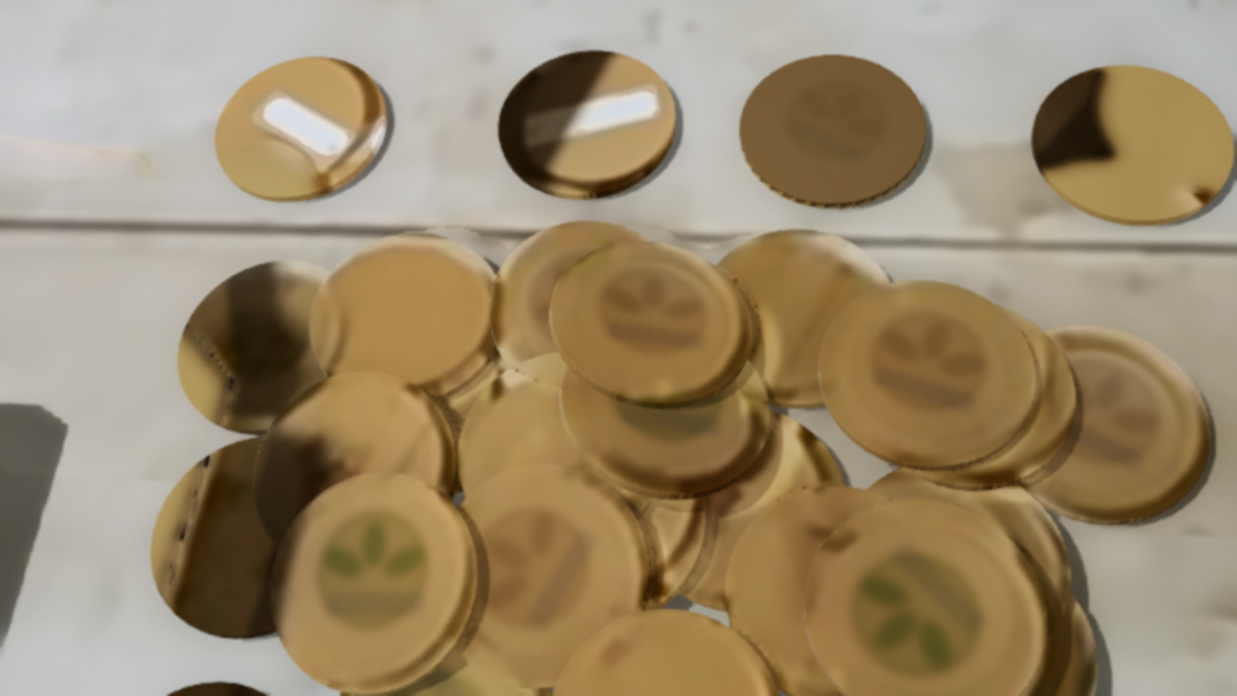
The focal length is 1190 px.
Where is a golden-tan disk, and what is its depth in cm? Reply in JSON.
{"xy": [877, 592], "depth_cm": 28.0}
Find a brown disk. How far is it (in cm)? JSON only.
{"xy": [880, 126], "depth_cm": 35.4}
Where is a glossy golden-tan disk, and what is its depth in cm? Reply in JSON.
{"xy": [279, 113], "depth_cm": 37.9}
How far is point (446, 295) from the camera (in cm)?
33.7
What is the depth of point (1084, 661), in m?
0.28
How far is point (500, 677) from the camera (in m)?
0.29
